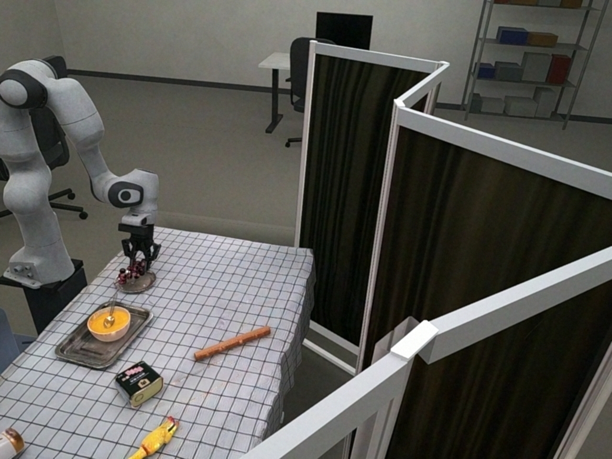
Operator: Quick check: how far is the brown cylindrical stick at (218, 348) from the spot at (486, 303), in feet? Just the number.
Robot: 3.4
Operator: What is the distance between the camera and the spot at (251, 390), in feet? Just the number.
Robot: 4.1
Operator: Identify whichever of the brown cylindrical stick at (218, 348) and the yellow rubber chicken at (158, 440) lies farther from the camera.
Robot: brown cylindrical stick
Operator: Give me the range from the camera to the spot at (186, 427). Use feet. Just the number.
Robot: 3.8
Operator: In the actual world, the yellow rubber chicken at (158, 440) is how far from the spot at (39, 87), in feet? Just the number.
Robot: 3.1
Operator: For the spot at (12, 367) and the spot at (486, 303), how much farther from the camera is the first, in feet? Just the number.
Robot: 2.8
